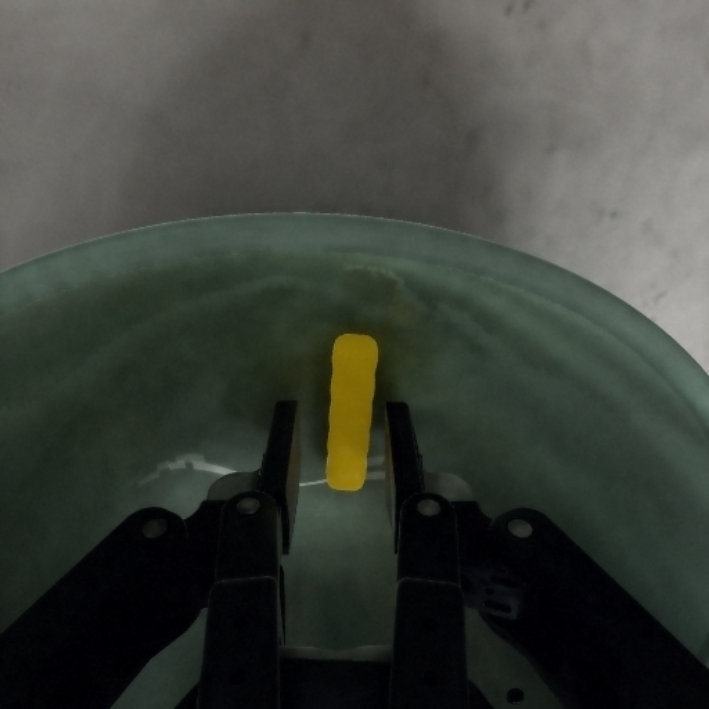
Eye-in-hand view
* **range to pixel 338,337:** 156 millimeters
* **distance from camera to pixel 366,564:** 187 millimeters
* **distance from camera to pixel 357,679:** 95 millimeters
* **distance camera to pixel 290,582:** 186 millimeters
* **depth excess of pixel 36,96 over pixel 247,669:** 44 millimeters
